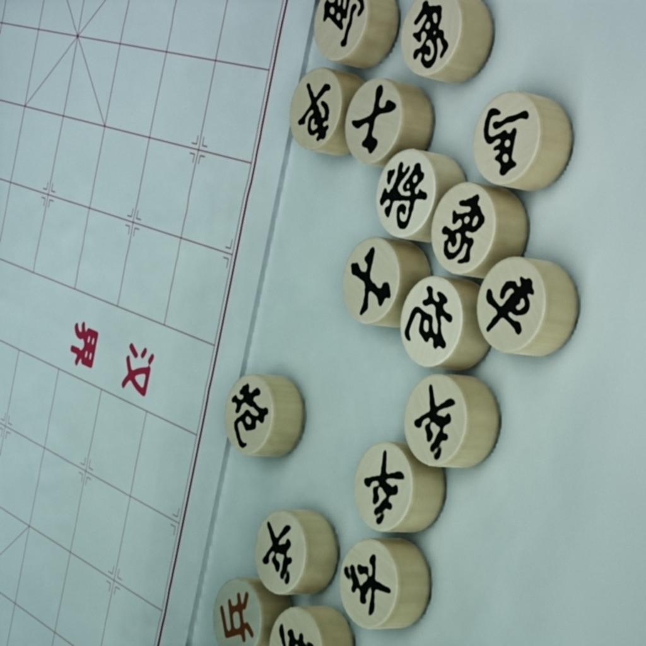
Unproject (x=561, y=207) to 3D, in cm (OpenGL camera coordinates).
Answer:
(6.2, 3.0, -44.9)

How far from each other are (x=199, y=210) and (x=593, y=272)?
0.571ft

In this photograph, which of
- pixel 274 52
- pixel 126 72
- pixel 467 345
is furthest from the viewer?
pixel 126 72

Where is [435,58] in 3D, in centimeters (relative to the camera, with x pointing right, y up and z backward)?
(3.1, 7.2, -47.2)

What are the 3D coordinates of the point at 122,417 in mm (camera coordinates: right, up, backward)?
(-69, -32, -597)

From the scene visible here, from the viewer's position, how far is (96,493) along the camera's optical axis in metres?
0.605

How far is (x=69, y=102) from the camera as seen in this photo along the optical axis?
0.643 metres

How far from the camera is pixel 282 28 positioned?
54.5 cm

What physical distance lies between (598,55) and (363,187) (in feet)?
0.309

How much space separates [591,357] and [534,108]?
0.065m

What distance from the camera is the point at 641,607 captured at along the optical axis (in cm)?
41.8

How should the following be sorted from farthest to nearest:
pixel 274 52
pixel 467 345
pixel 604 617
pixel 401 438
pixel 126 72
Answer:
pixel 126 72, pixel 274 52, pixel 401 438, pixel 467 345, pixel 604 617

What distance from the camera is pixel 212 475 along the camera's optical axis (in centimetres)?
55.4

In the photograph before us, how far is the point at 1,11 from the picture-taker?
0.690 meters

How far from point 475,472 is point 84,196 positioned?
0.225 m

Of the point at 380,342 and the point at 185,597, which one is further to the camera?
the point at 185,597

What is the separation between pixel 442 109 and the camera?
48.8cm

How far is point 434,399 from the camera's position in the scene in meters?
0.461

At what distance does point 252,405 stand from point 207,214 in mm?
77

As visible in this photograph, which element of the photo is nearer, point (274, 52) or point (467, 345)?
point (467, 345)

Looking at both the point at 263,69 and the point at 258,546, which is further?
the point at 263,69

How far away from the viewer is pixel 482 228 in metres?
0.453

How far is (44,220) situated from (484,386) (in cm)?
24.5
